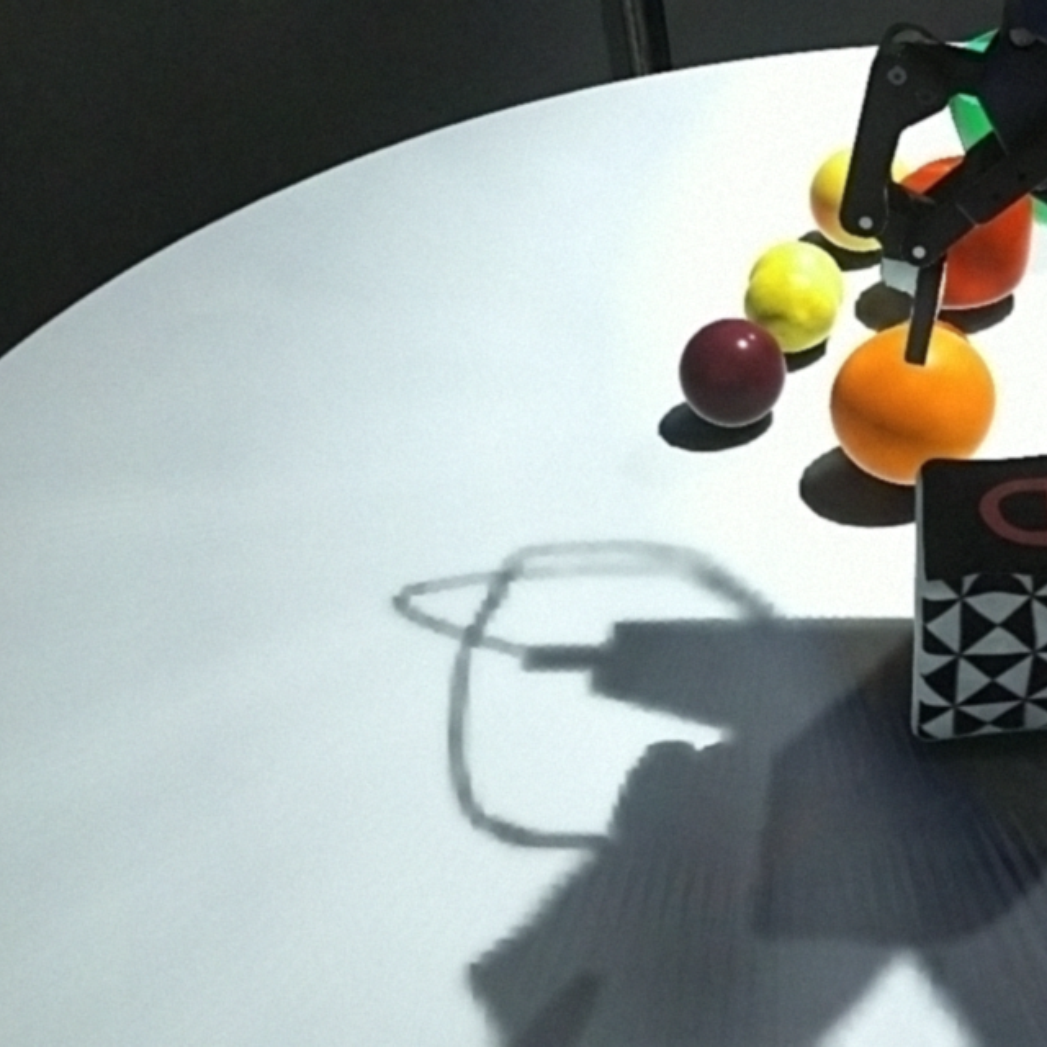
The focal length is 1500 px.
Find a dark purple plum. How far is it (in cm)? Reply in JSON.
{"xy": [753, 362], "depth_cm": 69.7}
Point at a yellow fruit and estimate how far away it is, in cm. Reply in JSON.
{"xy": [795, 283], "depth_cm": 74.4}
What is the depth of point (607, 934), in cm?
50.0
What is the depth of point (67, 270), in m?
1.13
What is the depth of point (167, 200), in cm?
119.3
